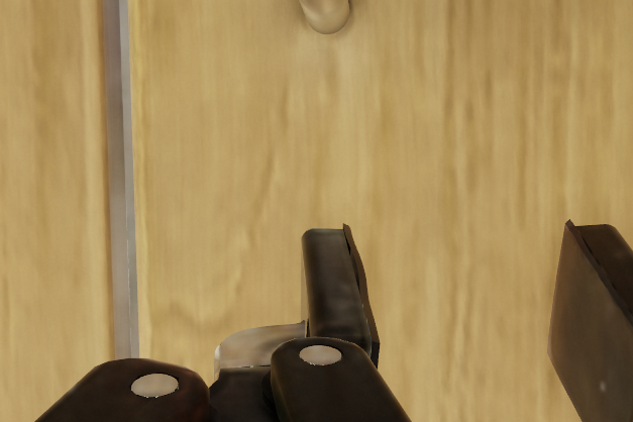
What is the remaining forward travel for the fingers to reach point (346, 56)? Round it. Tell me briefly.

5 centimetres.

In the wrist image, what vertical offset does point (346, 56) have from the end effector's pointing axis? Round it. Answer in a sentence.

I'd say 2 centimetres up.

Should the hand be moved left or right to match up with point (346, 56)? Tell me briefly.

Looks like left.

